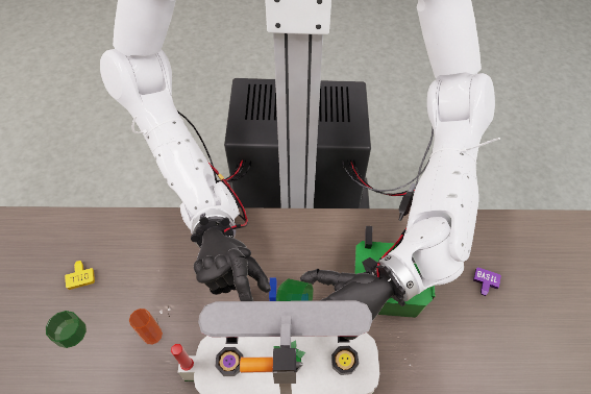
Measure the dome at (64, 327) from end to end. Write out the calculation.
True span: about 6.8 cm
Edges: (53, 316), (79, 342)
Span in the image = sqrt((79 - 53)^2 + (342 - 316)^2) = 37 px
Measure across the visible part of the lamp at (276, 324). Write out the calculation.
True span: about 23.1 cm
Edges: (199, 325), (370, 323)
Span in the image = sqrt((370 - 199)^2 + (325 - 323)^2) = 171 px
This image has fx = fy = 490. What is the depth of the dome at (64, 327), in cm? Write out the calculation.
Distance from the camera = focal length * true span / span in the image = 490 * 6.8 / 37 = 90.1 cm
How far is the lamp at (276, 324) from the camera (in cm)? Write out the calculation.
Distance from the camera = focal length * true span / span in the image = 490 * 23.1 / 171 = 66.2 cm
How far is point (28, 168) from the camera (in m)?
2.029
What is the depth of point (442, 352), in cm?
94.8
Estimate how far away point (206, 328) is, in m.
0.655
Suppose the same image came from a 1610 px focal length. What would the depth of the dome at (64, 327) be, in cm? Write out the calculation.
Distance from the camera = focal length * true span / span in the image = 1610 * 6.8 / 37 = 295.9 cm
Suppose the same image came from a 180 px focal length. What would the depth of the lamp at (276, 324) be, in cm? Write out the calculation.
Distance from the camera = focal length * true span / span in the image = 180 * 23.1 / 171 = 24.3 cm
